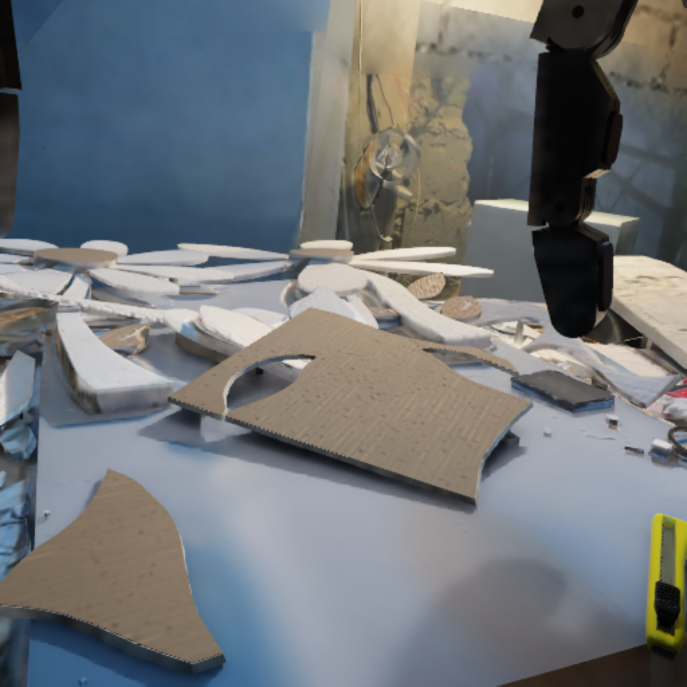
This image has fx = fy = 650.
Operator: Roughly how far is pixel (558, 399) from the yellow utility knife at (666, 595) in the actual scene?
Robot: 27.5 centimetres
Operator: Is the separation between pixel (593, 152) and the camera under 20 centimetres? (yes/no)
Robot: no
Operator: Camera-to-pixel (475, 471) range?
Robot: 41.0 centimetres
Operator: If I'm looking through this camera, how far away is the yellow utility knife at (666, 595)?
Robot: 29.8 centimetres
